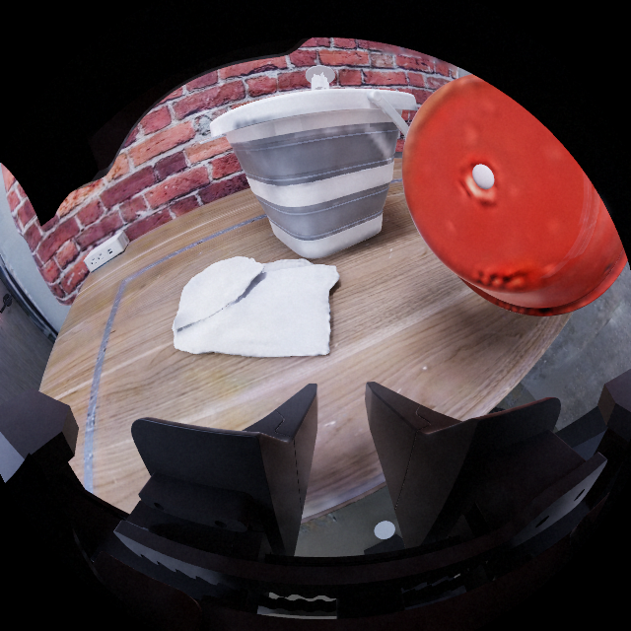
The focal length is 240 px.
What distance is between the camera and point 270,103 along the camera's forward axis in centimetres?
13.9

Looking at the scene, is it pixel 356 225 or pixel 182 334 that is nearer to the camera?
pixel 182 334

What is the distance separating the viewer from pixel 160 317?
0.939ft

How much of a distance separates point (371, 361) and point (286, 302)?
0.349 feet

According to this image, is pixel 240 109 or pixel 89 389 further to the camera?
pixel 89 389

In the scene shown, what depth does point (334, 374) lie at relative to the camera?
0.655 ft

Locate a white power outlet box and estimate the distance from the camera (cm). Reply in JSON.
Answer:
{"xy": [97, 256], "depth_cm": 47.1}

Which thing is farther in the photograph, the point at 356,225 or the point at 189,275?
the point at 189,275

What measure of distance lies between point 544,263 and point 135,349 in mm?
379

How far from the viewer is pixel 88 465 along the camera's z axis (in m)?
0.145

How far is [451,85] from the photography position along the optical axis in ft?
0.204

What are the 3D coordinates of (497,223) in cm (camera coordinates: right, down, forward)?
(7.7, -3.9, 7.8)

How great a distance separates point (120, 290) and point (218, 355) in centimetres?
32.5

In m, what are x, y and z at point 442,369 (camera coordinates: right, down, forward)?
(0.108, 0.046, 0.185)

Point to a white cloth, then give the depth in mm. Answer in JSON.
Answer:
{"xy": [233, 301], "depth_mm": 262}

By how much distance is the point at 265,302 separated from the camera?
257 millimetres

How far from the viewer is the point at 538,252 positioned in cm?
6.5

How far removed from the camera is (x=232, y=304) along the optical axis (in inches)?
10.47

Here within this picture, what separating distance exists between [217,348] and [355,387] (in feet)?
0.455
